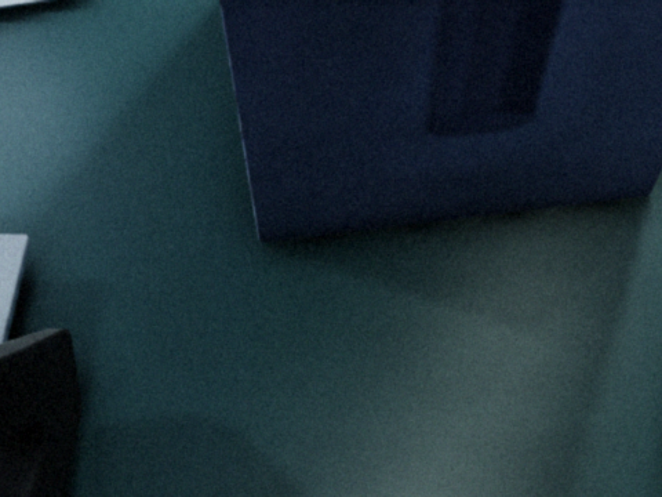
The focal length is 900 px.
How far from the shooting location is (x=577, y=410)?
0.132 meters

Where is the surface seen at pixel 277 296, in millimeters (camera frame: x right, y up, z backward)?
(-8, -8, -144)

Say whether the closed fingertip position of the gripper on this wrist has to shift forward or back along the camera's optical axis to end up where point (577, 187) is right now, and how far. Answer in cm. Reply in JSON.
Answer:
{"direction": "forward", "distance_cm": 1.9}

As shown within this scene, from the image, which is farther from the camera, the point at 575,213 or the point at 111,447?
the point at 575,213

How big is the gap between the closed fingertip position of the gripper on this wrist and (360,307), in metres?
0.017

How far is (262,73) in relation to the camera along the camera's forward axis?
115 mm

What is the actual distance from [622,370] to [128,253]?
8.1cm

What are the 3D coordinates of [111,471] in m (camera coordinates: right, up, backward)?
(-0.031, -0.032, -0.129)

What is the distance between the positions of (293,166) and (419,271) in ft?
0.095

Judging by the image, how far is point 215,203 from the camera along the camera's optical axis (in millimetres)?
154

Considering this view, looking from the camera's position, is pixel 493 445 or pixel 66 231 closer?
pixel 493 445

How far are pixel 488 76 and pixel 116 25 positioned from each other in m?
0.087

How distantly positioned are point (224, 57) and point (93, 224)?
4.3 centimetres

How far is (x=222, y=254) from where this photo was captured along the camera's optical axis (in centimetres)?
14.8

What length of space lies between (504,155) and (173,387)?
0.061m

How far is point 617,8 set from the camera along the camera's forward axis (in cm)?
11.3

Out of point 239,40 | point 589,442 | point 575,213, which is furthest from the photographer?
point 575,213

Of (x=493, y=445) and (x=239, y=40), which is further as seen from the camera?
(x=493, y=445)

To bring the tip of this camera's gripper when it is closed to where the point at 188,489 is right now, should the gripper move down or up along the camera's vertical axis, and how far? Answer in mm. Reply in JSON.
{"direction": "down", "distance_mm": 18}

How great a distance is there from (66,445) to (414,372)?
0.051 metres

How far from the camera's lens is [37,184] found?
0.514ft

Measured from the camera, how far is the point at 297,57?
0.113m

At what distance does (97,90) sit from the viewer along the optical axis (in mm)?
168

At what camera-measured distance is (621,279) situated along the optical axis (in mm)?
144

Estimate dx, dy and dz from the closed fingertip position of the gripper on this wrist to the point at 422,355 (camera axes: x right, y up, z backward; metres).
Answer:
(0.007, -0.001, -0.011)

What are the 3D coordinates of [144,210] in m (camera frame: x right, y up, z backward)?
(-0.032, 0.006, -0.153)

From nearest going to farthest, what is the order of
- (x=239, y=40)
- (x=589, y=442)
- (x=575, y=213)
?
(x=239, y=40) → (x=589, y=442) → (x=575, y=213)
